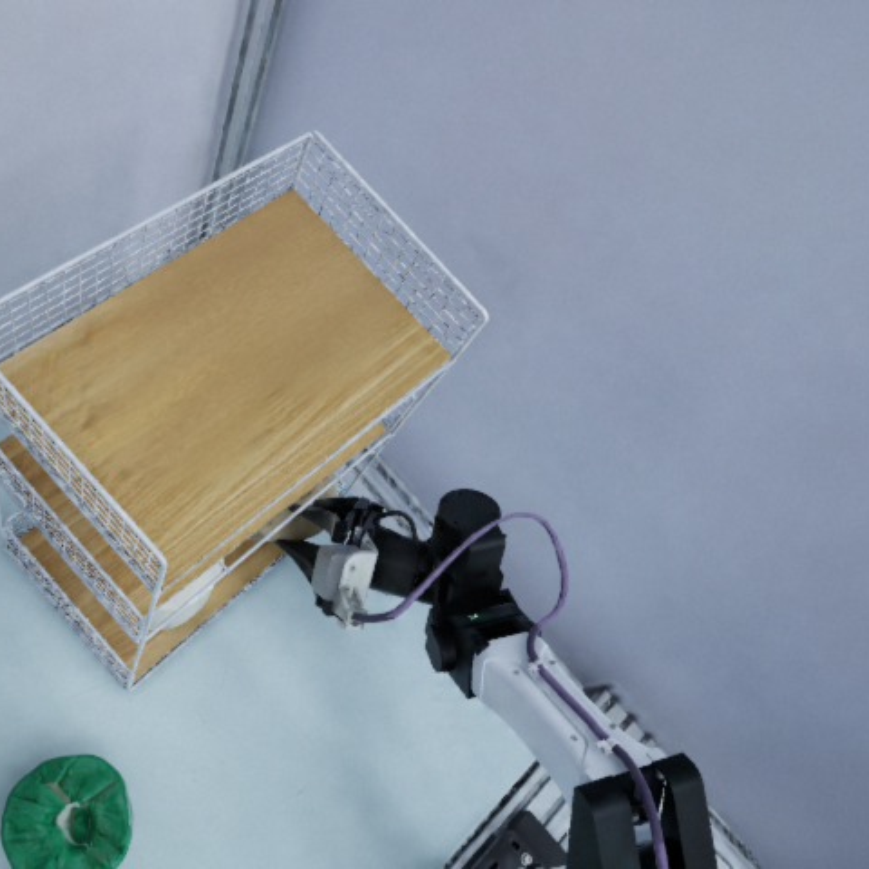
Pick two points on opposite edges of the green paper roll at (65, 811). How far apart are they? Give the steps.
True size ≈ 10.8 cm
Edges: (3, 811), (133, 811)
Size in pixels = 133 - 3 = 130 px
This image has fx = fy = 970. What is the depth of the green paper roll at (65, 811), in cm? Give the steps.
Distance = focal length × true size / size in pixels = 970 × 10.8 / 130 = 80.6 cm
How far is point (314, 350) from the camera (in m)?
0.738
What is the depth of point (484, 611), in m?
0.866
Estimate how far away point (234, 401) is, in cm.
70.1
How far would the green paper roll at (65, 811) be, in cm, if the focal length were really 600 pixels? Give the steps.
Distance = focal length × true size / size in pixels = 600 × 10.8 / 130 = 49.8 cm
